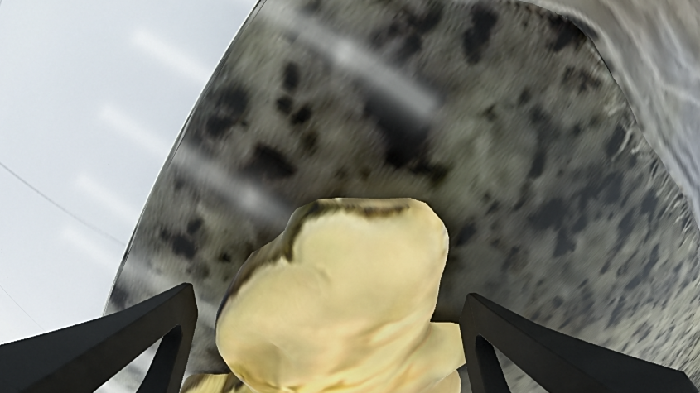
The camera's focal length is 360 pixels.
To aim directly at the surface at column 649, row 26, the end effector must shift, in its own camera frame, up.
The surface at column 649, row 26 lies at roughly 3.4 in from the camera.
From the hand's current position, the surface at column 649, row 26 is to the right.
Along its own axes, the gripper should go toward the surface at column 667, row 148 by 5.1 in right and 2.1 in up.
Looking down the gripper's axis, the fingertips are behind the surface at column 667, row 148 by 0.2 in.
